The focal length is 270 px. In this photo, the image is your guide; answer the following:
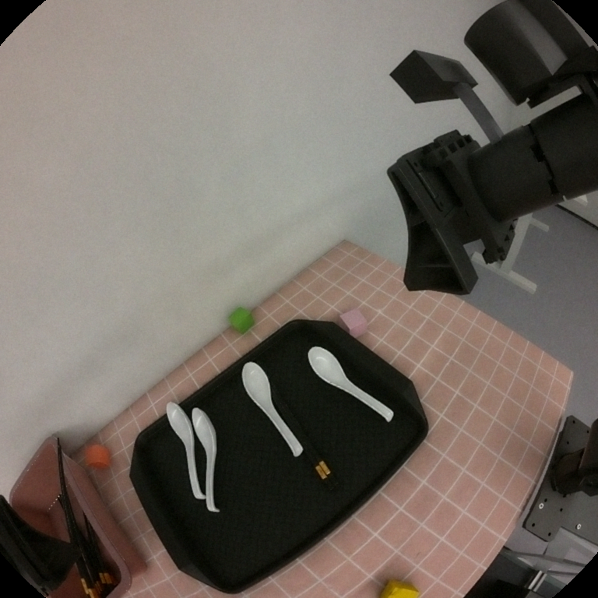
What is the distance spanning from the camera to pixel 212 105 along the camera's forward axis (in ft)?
0.945

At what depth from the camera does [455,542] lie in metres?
0.203

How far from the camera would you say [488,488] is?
24.0cm

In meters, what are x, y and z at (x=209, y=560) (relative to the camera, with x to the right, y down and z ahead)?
(-0.121, 0.354, 0.228)

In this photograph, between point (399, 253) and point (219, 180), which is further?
point (399, 253)

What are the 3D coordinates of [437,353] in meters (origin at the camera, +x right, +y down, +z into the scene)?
(0.230, 0.091, 0.404)

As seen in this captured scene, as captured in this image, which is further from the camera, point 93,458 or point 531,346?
point 531,346

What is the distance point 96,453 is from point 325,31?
0.844m

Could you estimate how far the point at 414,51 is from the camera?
0.095 m

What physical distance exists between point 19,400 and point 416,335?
68.4 centimetres

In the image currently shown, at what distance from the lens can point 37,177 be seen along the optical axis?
179 millimetres

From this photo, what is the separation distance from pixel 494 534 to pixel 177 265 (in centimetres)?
60.5

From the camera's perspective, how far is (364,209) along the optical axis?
650 millimetres

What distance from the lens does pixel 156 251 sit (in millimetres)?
344

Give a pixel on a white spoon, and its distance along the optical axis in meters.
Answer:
[173,409], 0.381 meters

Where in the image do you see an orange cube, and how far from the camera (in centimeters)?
(93, 459), 31.1 centimeters

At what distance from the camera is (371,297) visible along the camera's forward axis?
1.673ft

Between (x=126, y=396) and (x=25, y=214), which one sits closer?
(x=25, y=214)

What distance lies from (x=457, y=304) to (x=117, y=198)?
58.3 centimetres

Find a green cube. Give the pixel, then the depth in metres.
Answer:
(240, 321), 0.478 metres
